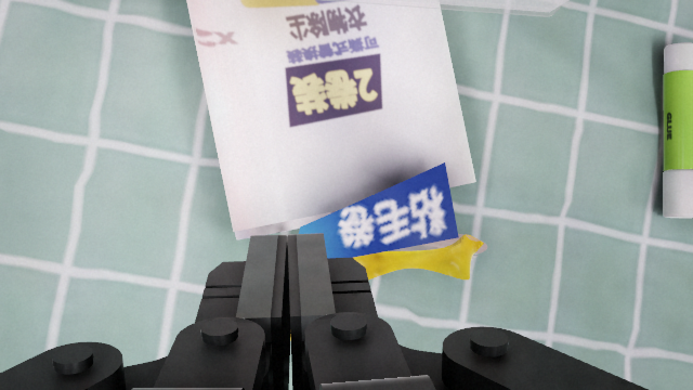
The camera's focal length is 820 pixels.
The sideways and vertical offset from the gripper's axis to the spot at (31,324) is 4 inches left and 3 inches down.
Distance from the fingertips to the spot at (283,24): 6 inches.
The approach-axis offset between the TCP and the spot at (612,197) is 8 inches.
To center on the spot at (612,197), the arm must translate right.
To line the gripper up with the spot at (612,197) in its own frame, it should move 5 inches right and 2 inches down.
